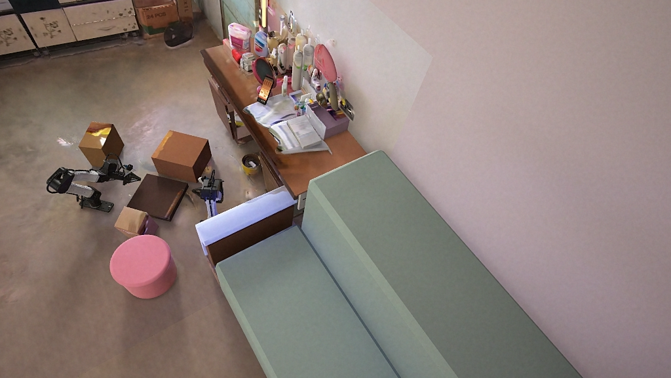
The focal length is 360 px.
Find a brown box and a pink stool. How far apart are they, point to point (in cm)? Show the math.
Brown box: pixel (192, 161), depth ≈ 248.9 cm
Pink stool: pixel (139, 268), depth ≈ 197.8 cm
Gap across the image ≈ 62.2 cm
Depth gap = 248.9 - 197.8 = 51.1 cm
Total distance = sqrt(gap across the image^2 + depth gap^2) = sqrt(62.2^2 + 51.1^2) = 80.5 cm
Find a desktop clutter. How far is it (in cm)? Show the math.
Location: (333, 119)
Opposite edges: (300, 86), (347, 128)
Apparent size = sqrt((347 - 300)^2 + (128 - 86)^2) = 63 px
Actual size ≈ 40.2 cm
Depth = focal length * actual size / apparent size = 360 * 40.2 / 63 = 229.7 cm
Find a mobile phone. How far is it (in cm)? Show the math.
Location: (264, 95)
Opposite edges: (261, 102), (270, 77)
Apparent size = sqrt((270 - 261)^2 + (102 - 77)^2) = 27 px
Actual size ≈ 16.0 cm
Depth = focal length * actual size / apparent size = 360 * 16.0 / 27 = 213.3 cm
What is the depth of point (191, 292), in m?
2.187
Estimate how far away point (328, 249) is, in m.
1.921
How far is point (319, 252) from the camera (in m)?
2.072
